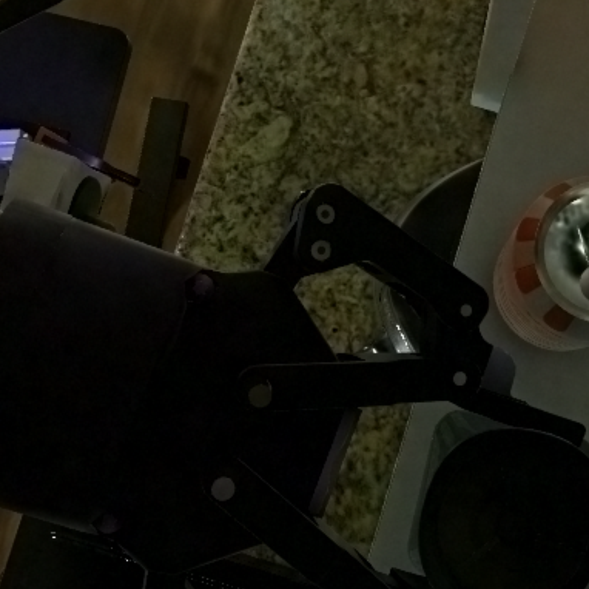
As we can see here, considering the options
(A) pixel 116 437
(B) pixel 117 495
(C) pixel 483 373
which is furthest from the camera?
(C) pixel 483 373

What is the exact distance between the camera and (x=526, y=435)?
25.4 centimetres

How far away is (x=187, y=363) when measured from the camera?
24.6cm

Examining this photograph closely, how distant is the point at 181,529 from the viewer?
0.247 m

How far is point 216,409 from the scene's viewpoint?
248 mm

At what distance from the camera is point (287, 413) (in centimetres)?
25.1

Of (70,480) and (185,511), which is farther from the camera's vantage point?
(185,511)

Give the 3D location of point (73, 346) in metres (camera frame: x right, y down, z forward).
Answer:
(-0.049, 0.012, 0.217)

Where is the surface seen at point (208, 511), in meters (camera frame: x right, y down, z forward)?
(-0.022, 0.056, 0.248)

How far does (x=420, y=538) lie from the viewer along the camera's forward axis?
25.6 cm

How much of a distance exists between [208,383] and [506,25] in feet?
0.820

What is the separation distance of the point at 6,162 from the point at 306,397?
1106 mm

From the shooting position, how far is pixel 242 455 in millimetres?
249

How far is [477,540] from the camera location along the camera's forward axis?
0.253m

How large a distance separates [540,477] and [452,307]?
0.053 m

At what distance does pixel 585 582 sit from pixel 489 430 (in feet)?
0.157

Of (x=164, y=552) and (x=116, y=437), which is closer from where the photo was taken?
(x=116, y=437)

